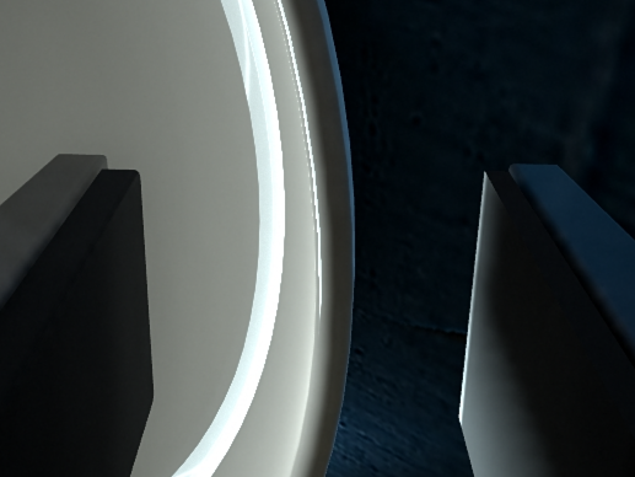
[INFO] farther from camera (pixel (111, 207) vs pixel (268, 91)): pixel (268, 91)
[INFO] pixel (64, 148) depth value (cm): 12.3
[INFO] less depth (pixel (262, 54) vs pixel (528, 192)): pixel (528, 192)
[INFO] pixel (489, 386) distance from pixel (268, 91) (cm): 5.0
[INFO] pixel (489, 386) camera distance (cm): 6.8
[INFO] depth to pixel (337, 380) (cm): 8.5
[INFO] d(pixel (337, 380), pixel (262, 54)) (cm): 4.1
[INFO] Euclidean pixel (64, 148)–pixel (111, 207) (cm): 6.4
